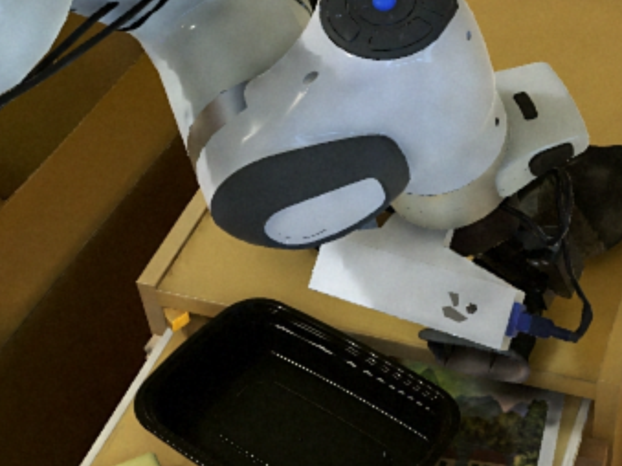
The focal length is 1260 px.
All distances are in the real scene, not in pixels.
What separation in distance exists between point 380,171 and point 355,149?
20 mm

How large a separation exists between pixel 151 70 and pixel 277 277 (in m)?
0.389

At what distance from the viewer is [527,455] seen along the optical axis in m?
0.904

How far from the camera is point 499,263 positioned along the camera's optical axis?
2.825 feet

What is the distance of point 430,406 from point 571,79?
1.351ft

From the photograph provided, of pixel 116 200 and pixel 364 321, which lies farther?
pixel 116 200

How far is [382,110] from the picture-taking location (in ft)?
2.175

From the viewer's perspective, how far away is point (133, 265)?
121.8cm

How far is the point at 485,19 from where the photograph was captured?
1.263 meters

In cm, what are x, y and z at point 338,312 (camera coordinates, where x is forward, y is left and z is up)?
(98.7, -2.2, -6.2)

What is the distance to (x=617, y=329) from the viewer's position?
0.935 metres

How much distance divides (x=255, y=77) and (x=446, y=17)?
0.110 metres

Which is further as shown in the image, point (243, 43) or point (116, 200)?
point (116, 200)

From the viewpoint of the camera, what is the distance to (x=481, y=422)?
93.0 centimetres

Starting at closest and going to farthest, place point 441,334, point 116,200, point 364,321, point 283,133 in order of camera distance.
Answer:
1. point 283,133
2. point 441,334
3. point 364,321
4. point 116,200

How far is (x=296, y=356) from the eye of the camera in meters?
0.989

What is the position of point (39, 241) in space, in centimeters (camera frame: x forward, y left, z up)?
(114.2, 24.0, -0.8)
